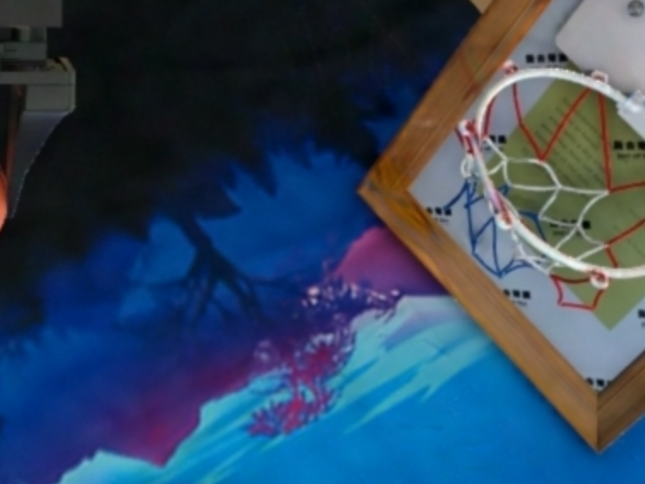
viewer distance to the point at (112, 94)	100 centimetres
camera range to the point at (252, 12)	107 centimetres
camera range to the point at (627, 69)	83 centimetres
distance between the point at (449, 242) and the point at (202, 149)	20 centimetres
